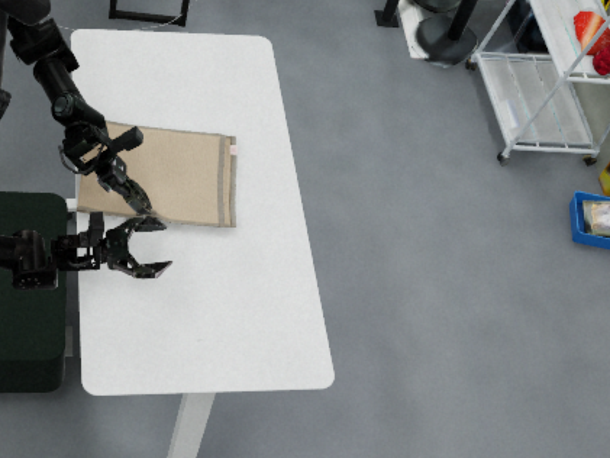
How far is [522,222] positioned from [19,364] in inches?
80.74

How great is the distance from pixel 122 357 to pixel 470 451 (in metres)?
1.43

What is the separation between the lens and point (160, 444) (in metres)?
3.07

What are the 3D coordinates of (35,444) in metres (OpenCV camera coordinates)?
(-0.807, 0.645, 2.980)

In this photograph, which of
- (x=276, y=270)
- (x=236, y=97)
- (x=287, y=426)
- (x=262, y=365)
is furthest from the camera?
(x=287, y=426)

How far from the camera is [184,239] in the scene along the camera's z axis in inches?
101.46

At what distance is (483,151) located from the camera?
415.9 cm

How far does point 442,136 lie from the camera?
4.16m

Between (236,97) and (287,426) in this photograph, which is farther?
(287,426)

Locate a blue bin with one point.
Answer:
[577,222]

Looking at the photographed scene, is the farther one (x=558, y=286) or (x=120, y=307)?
(x=558, y=286)

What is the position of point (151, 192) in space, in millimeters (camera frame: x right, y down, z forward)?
(-401, -96, 2631)

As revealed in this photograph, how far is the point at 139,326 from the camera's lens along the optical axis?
2396mm

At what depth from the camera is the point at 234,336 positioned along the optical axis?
243.6cm

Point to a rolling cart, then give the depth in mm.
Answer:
(539, 109), 3907 mm

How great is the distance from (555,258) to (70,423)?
1924 millimetres

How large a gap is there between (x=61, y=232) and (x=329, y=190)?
1.16m

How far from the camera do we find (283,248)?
262.8 centimetres

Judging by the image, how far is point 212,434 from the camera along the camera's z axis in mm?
3133
